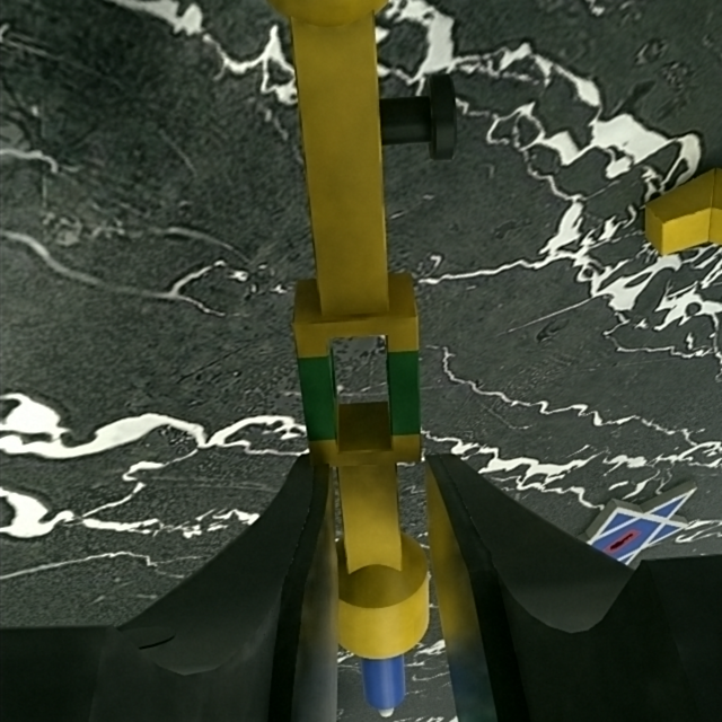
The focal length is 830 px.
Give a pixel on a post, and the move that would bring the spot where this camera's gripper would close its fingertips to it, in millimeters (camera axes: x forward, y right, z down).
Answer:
(336, 97), offset (-41, -4, -45)

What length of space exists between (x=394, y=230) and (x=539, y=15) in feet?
0.210

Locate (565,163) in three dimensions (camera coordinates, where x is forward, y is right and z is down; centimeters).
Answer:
(22.9, 5.6, -5.4)

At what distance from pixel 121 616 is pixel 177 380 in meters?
0.140

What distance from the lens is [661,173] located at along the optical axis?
0.815ft

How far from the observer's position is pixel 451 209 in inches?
8.90

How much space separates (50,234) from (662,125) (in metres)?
0.165

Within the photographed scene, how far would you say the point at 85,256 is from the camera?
7.56 inches

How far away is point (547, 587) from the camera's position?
0.265 feet

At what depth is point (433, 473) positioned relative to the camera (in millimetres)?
129

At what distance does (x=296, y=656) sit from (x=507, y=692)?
0.066 feet

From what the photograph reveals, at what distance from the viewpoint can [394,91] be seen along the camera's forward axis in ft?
0.623

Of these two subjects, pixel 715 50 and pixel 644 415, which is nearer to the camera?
pixel 715 50

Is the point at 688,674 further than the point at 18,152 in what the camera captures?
No

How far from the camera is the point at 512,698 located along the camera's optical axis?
0.255 feet

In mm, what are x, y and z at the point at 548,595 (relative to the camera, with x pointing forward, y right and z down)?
(78, 18, 22)

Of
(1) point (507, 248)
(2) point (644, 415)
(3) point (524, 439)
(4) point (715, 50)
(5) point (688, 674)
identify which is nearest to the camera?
(5) point (688, 674)

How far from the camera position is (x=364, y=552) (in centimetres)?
14.9

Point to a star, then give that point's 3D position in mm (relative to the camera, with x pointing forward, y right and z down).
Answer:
(618, 542), at (478, 148, 104)
